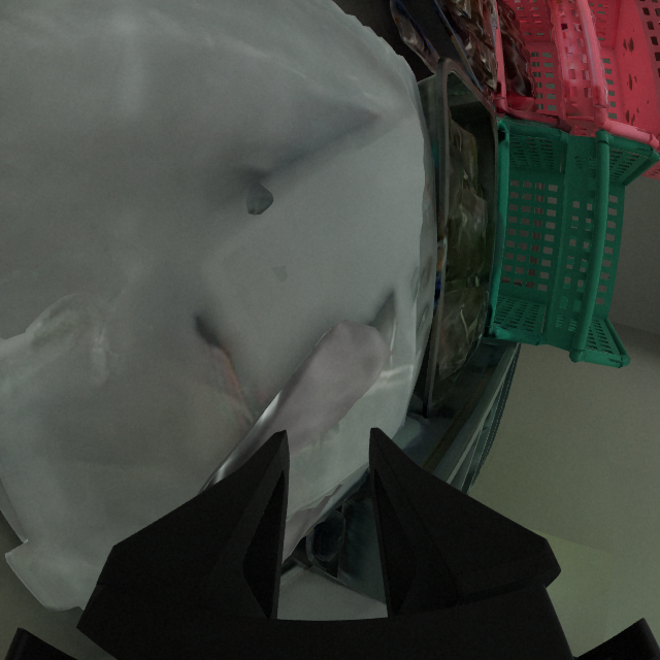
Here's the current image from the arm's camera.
Operator: Of the spot at pixel 364,236 and the green basket at pixel 524,163, which has the smaller depth?
Robot: spot at pixel 364,236
Operator: Given 60cm, is the pink basket at pixel 575,106 nearer the camera than that? (yes/no)
Robot: Yes.
Operator: I need the actual distance from the spot at pixel 404,127 to the green basket at pixel 524,163, not the on-screen one. Measure in centimetres. Number only.
Robot: 54.6
Operator: Does the camera see the spot at pixel 404,127 from a shorter distance than the spot at pixel 164,403? (yes/no)
Robot: No.
Operator: how much behind the spot at pixel 492,199 is the spot at pixel 523,486
Measure in centimetres. Number only.
Robot: 26.7
